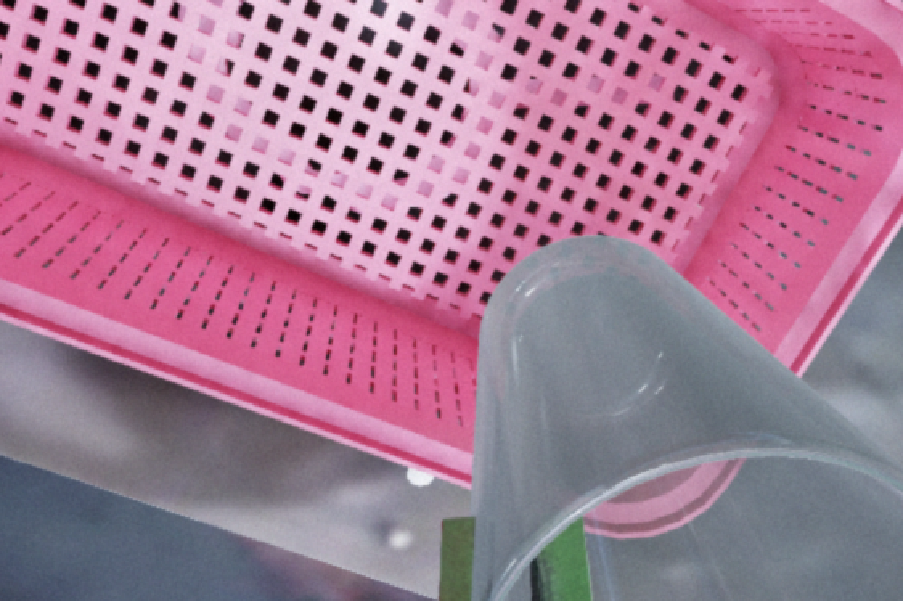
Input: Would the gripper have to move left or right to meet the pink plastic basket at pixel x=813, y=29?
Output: Right.
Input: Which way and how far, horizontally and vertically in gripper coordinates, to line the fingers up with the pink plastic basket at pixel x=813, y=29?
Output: Right by 2.8 in / up by 2.9 in.
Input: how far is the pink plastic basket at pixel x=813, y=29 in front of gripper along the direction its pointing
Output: Around 4.0 in.
